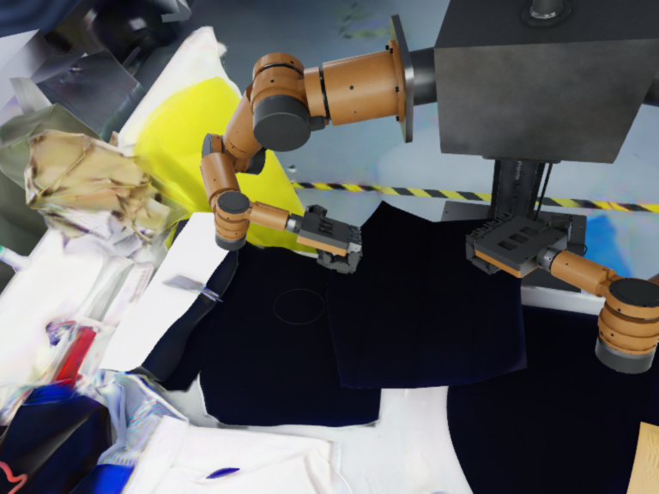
[INFO] the point at 60,463 ↔ the whitish tube at 22,262 distance: 0.66 m
[INFO] closer to camera (the point at 113,456 vs the point at 191,334): the point at 113,456
[INFO] nearest pick (the whitish tube at 22,262, the point at 484,445): the point at 484,445
